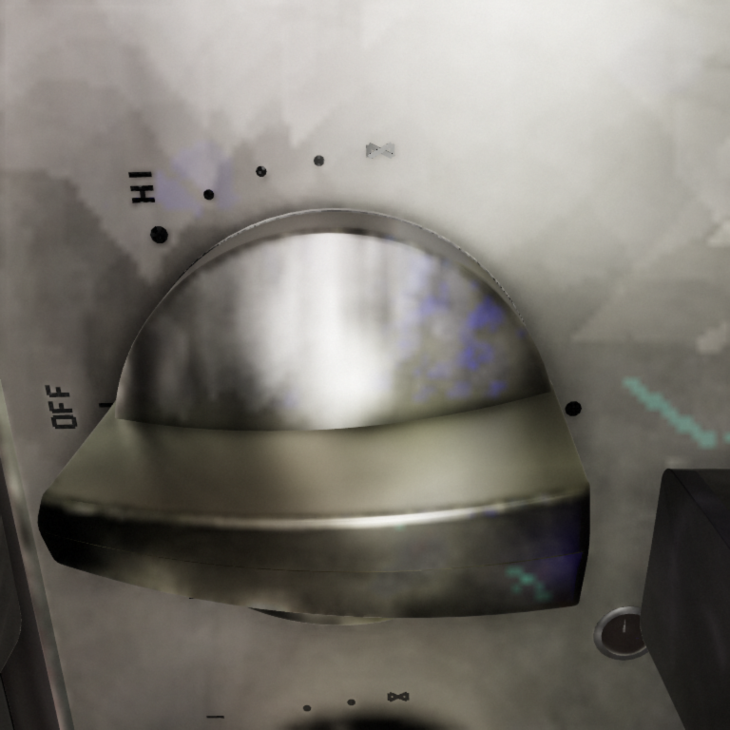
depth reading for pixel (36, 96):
0.094m
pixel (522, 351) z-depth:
0.090m
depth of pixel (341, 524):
0.071m
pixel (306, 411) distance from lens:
0.087m
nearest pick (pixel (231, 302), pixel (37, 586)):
pixel (231, 302)
